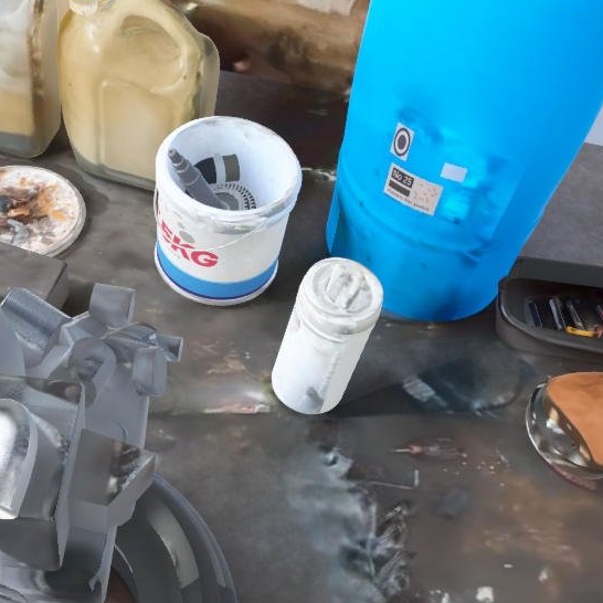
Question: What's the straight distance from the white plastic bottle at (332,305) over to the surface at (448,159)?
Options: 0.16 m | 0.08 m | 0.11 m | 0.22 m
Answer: 0.22 m

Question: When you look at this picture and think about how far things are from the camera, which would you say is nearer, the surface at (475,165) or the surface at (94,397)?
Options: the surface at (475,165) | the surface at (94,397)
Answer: the surface at (94,397)

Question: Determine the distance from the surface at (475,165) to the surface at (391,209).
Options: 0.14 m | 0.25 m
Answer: 0.14 m

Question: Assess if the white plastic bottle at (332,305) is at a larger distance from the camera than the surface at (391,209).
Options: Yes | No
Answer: No

